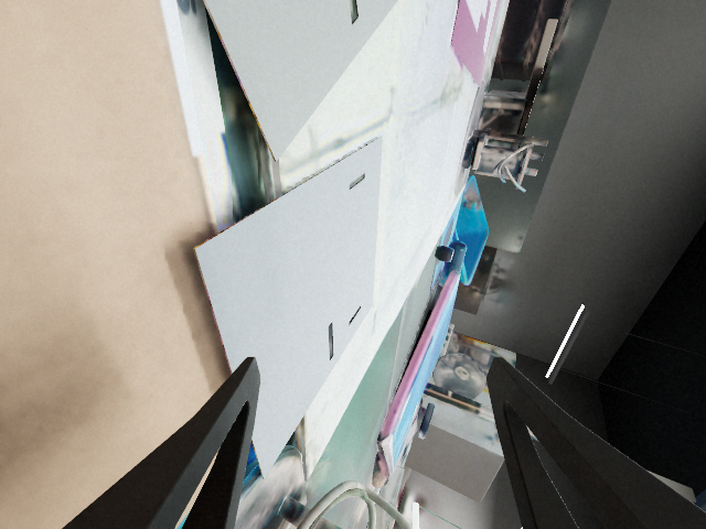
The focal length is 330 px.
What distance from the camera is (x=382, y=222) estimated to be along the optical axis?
0.362 meters

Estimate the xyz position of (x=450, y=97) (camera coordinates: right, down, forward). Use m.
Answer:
(0.155, -0.265, 0.531)

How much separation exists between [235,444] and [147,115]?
0.114 meters

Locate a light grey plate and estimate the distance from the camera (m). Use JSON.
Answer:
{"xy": [296, 289], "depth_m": 0.213}

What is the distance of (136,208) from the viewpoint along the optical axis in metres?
0.117

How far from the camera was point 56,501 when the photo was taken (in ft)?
0.392

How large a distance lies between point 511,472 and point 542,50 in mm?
989

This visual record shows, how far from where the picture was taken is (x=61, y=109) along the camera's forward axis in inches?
3.56

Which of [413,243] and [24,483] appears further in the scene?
[413,243]

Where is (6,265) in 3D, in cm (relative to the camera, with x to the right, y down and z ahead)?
(-9.2, 0.0, 8.9)

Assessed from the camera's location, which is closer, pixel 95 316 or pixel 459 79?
pixel 95 316

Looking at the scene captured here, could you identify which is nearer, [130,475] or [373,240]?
[130,475]

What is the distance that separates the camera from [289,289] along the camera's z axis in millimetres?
206

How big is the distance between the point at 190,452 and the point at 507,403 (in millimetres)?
101

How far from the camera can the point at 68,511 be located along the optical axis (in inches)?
4.91

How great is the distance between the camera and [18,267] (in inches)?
3.59

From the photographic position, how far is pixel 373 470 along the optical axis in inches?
39.84

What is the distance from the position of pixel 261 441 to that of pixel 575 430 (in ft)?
0.633
